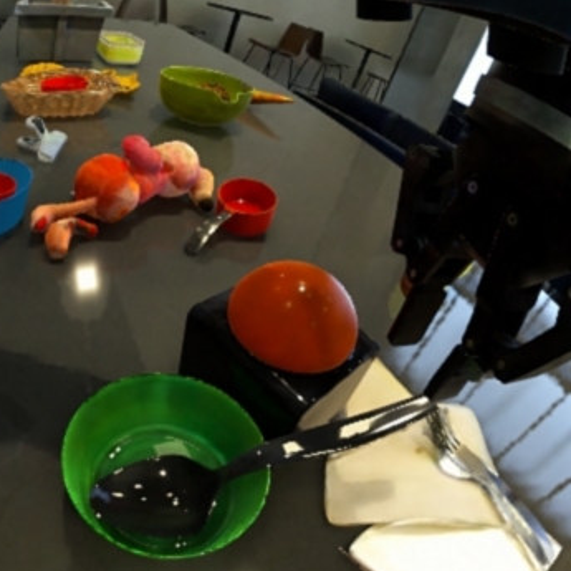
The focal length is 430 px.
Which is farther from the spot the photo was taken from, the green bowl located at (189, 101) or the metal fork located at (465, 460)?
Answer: The green bowl
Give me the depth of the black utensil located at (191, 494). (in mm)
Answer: About 241 mm
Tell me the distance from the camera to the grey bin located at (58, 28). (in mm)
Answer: About 888 mm
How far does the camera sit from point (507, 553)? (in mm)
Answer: About 259 mm
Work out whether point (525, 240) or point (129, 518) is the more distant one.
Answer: Point (129, 518)
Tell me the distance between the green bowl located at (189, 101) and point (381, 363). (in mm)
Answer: About 570 mm
